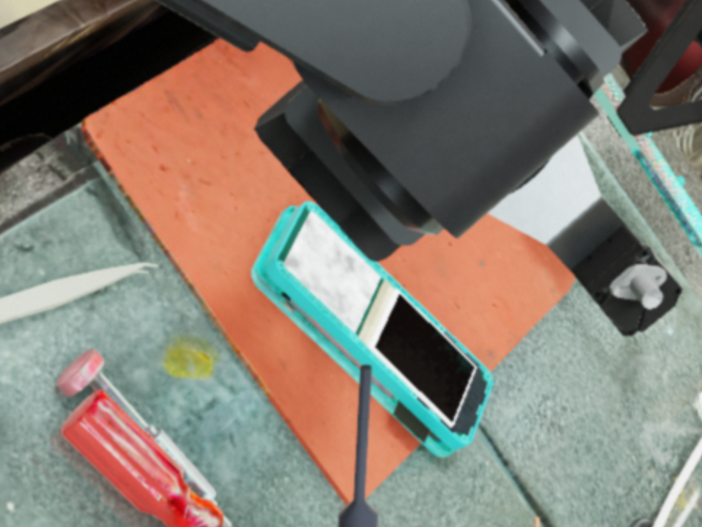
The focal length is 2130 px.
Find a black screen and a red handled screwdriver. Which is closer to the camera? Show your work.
Black screen: pixel (409, 330), depth ≈ 95.1 cm
Red handled screwdriver: pixel (127, 451), depth ≈ 80.8 cm
Depths: 80.8 < 95.1
Closer: red handled screwdriver
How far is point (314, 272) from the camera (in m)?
0.931
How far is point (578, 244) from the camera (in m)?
0.731
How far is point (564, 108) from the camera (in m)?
0.623
